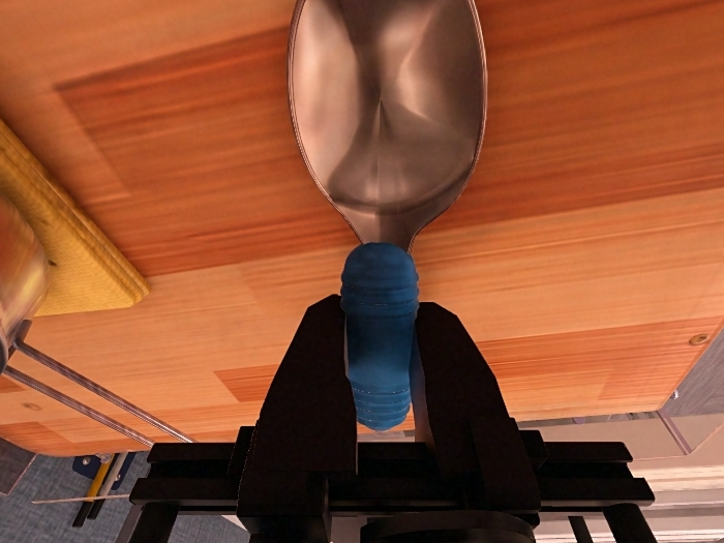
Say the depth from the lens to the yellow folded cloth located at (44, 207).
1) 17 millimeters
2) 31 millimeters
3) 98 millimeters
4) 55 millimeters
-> 3
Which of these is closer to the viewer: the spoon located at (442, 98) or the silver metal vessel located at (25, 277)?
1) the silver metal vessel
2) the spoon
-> 2
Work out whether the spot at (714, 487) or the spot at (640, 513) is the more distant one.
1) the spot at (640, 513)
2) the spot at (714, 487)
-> 2
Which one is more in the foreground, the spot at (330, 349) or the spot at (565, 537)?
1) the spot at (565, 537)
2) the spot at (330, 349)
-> 2
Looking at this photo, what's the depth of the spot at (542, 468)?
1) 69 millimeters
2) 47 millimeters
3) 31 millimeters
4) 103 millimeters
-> 1
